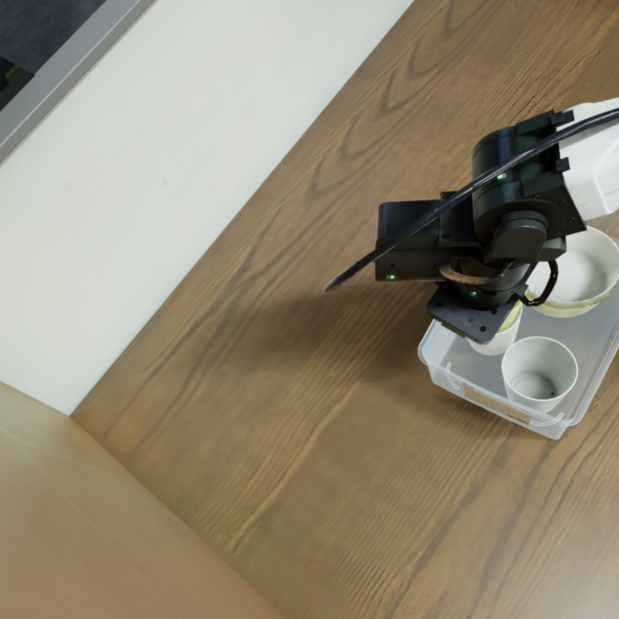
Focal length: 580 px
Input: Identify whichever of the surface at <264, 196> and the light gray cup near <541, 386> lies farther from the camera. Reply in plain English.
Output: It's the surface at <264, 196>.
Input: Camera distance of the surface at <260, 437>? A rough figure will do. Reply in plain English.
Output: Depth: 78 cm.
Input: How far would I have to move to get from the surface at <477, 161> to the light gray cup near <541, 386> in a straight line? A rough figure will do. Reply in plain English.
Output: That's roughly 39 cm.
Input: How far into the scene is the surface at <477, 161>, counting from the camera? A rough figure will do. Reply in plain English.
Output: I'd estimate 43 cm.
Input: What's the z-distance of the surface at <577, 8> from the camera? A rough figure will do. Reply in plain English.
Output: That's 101 cm.
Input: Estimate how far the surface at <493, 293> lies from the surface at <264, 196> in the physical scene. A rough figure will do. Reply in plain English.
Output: My estimate is 56 cm.
